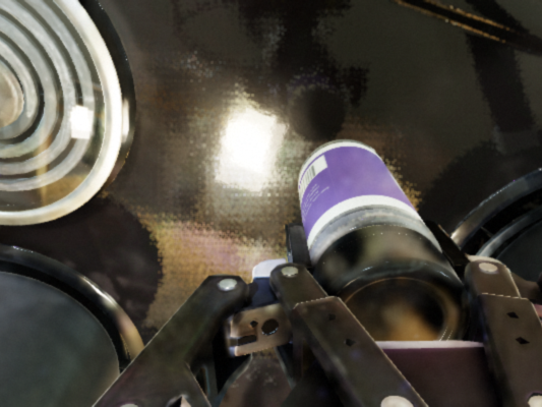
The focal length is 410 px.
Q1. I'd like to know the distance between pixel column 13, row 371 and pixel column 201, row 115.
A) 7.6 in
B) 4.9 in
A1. A)

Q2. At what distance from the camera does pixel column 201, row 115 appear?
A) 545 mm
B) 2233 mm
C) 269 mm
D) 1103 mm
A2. C)

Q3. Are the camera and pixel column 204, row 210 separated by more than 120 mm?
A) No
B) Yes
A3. B)

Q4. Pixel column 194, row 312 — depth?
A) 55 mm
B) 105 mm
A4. B)

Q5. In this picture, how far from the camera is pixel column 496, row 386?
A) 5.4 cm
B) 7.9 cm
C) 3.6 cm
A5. B)

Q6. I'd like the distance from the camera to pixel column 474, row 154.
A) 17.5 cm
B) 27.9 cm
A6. B)

